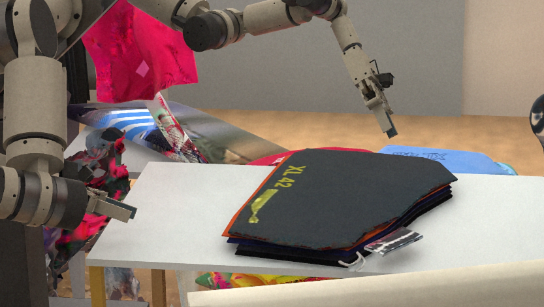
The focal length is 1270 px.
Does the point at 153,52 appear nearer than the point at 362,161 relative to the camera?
No

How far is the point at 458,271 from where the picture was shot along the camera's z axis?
1253 millimetres

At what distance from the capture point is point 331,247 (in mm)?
2080

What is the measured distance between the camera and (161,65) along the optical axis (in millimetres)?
3095

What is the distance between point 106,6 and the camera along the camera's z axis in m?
2.323

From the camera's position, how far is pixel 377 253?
206.0 cm

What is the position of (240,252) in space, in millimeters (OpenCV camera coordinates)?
(-53, 167, 2132)

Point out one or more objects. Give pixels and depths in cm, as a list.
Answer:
- multicoloured strip (171, 135): 328.5 cm
- dark grey shorts (362, 203): 224.4 cm

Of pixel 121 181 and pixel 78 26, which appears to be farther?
pixel 121 181

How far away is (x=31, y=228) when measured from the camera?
2654 millimetres

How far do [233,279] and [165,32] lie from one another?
66.2 centimetres

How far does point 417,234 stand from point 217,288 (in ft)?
3.010

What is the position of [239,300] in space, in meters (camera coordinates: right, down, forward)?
(-0.031, 0.138, 1.199)

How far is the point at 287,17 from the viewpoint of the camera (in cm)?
268.4

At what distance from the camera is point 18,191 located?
1.882 meters

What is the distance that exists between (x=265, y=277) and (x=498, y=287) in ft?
5.053

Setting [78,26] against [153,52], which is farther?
[153,52]

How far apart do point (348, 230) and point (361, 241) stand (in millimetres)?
32
